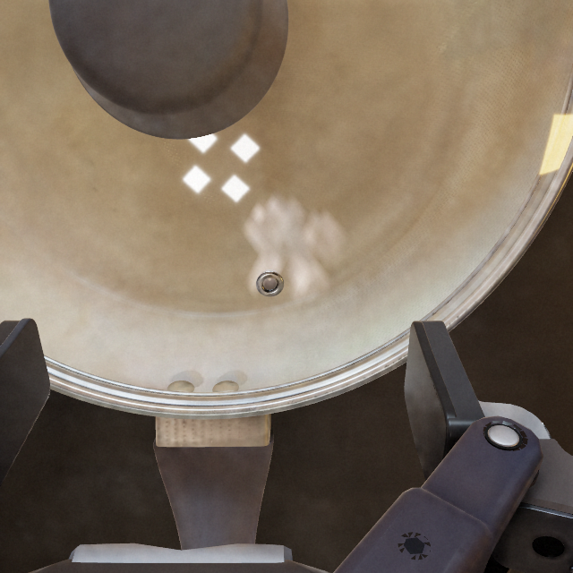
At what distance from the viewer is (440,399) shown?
0.350 ft

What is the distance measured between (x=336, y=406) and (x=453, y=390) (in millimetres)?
194

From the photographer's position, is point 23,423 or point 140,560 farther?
point 23,423

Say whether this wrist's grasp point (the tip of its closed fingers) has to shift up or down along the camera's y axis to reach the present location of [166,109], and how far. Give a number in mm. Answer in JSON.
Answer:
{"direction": "up", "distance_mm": 55}

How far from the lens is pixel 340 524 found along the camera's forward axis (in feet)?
1.036

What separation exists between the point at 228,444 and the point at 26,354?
4.83 inches

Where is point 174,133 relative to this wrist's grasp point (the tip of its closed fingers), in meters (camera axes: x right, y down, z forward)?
(-0.019, -0.054, 0.022)

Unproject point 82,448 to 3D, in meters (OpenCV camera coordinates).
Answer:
(-0.106, 0.085, 0.307)

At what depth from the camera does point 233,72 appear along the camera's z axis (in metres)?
0.148

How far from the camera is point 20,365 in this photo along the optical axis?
12.6cm

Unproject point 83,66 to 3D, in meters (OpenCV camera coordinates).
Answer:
(-0.050, -0.055, 0.147)

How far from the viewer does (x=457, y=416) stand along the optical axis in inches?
4.04

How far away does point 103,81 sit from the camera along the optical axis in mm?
147

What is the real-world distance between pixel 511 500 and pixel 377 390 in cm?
21.6

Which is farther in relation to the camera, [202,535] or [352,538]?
[352,538]

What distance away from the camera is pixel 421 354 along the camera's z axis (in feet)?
0.400

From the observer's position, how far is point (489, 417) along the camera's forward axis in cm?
9.7

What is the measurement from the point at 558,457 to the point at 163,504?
25.9 centimetres

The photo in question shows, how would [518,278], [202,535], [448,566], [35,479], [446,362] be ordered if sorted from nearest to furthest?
[448,566], [446,362], [202,535], [518,278], [35,479]

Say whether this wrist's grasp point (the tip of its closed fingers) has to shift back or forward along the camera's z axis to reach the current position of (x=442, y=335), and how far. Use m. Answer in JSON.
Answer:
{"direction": "back", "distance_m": 0.023}

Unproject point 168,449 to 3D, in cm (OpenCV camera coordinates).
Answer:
(-4.7, 6.6, 23.8)

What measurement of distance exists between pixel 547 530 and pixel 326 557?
0.257 m

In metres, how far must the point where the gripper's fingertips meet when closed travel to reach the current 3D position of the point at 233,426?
0.098

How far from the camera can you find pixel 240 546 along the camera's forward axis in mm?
80

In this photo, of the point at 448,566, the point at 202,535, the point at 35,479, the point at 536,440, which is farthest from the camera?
the point at 35,479

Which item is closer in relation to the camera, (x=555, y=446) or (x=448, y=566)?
(x=448, y=566)

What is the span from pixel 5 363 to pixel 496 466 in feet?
0.309
